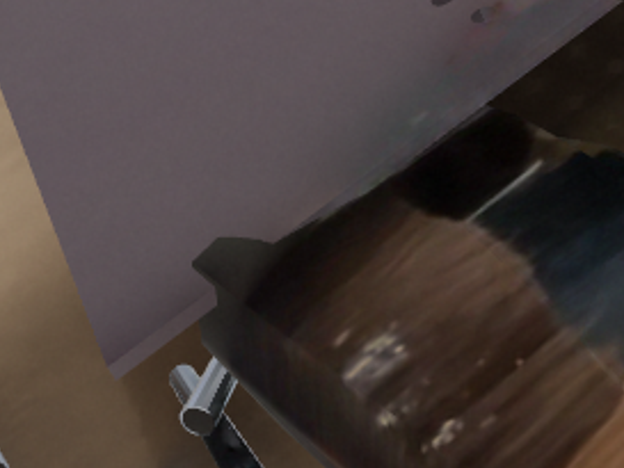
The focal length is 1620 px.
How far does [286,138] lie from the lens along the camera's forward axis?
356 mm

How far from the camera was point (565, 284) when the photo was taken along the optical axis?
315 millimetres

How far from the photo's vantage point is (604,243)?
0.320 m

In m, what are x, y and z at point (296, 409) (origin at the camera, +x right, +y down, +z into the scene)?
(-0.003, 0.034, 0.318)

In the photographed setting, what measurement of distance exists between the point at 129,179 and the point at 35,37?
8.5 centimetres

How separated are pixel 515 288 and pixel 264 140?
0.242 ft

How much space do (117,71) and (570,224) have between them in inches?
5.29

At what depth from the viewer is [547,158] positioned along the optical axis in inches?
13.28

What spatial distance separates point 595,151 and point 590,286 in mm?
51

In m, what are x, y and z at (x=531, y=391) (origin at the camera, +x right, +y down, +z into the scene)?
(0.041, 0.029, 0.300)

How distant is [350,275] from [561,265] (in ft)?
0.136

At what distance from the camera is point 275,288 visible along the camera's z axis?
12.55 inches

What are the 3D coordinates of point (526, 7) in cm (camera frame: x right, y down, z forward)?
(4.8, -5.1, 35.9)

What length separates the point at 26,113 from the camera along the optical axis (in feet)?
1.336

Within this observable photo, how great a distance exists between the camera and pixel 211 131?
0.370m

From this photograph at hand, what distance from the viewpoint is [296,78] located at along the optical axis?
0.373 metres

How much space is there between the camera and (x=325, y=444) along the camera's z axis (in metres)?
0.315

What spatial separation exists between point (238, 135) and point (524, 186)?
6.9 centimetres
